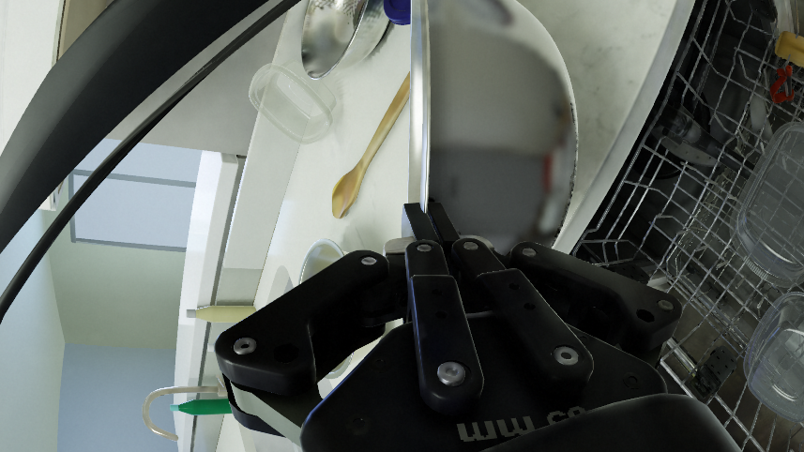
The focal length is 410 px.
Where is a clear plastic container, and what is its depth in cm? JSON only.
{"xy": [293, 108], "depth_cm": 83.8}
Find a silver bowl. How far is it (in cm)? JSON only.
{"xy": [522, 113], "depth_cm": 17.2}
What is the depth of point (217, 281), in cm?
107.5
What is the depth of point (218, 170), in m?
0.90
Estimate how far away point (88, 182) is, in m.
0.07
